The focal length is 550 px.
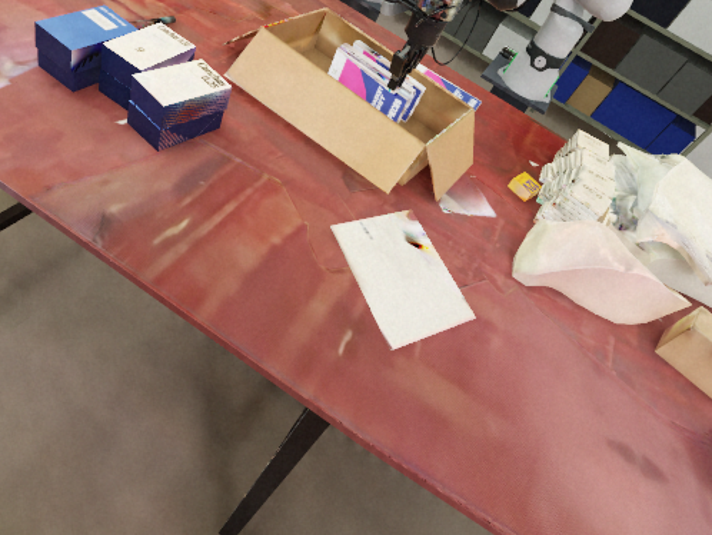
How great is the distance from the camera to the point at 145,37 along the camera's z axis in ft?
3.342

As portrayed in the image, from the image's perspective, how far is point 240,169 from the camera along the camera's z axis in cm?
105.0

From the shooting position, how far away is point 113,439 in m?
1.604

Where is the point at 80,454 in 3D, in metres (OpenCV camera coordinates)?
(-0.794, 0.538, 1.545)

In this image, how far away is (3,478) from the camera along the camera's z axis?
1.433 m

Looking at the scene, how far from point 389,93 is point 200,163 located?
49.4 centimetres

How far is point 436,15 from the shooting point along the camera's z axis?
1.096 meters

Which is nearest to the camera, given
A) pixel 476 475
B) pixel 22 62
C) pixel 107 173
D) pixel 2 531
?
pixel 476 475

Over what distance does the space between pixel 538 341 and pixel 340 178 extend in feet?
1.656

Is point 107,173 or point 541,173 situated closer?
point 107,173

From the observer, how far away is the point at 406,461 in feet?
2.635

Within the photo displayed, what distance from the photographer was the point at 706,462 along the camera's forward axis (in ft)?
3.395

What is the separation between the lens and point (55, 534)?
55.49 inches

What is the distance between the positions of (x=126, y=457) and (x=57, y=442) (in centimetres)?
19.6

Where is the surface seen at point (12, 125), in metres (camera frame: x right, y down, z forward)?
(-0.595, -0.246, 0.902)

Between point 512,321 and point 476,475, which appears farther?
point 512,321

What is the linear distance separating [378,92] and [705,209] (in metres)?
0.783
